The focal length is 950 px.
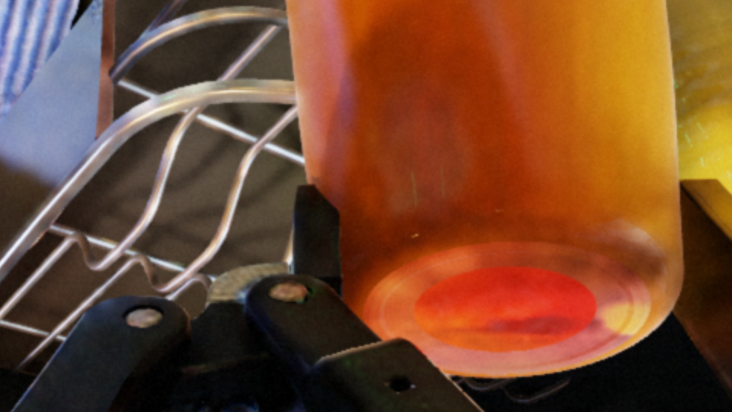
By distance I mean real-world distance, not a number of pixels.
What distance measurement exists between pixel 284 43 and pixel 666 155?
210 millimetres

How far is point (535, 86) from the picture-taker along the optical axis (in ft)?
0.483

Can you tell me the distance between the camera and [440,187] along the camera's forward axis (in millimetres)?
141

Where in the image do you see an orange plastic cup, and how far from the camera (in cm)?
(533, 210), 13.8 cm

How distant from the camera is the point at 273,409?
0.405ft

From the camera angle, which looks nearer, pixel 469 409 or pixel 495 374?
pixel 469 409

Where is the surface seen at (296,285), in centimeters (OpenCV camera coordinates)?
(-0.9, 1.1, 12.5)

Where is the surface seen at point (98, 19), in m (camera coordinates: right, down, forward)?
(-0.078, -0.054, 0.275)

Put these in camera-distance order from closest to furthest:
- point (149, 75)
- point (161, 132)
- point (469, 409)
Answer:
point (469, 409) → point (149, 75) → point (161, 132)

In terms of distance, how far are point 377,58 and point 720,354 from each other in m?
0.070

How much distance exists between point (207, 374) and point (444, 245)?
0.138ft

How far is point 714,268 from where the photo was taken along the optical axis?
0.151 m

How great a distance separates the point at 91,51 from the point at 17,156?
4.7 cm

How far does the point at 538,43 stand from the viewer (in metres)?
0.151

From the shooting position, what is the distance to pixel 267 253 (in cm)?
44.9

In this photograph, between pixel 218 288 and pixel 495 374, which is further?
pixel 495 374

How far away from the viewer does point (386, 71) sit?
0.154 meters

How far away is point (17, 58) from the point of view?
1.196ft
